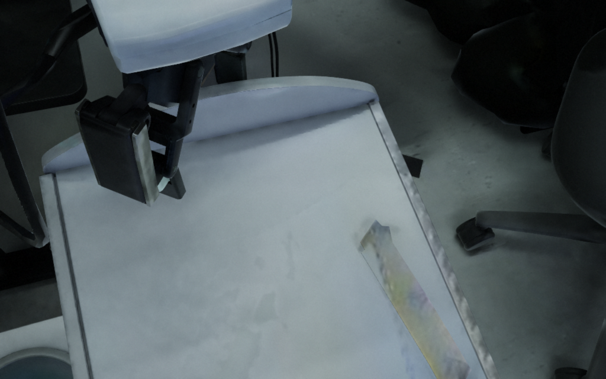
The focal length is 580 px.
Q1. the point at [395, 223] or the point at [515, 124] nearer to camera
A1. the point at [395, 223]

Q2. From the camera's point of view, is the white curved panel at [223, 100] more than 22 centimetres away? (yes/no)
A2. yes

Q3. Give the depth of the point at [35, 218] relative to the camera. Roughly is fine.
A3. roughly 18 centimetres

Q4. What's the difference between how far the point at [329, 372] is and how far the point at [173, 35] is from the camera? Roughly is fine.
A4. roughly 18 centimetres

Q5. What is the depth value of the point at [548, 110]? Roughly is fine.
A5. roughly 135 centimetres

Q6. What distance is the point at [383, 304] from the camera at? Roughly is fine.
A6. roughly 39 centimetres

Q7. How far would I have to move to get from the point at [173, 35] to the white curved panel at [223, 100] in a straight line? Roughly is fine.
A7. roughly 21 centimetres

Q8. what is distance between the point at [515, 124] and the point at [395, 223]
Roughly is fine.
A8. roughly 113 centimetres

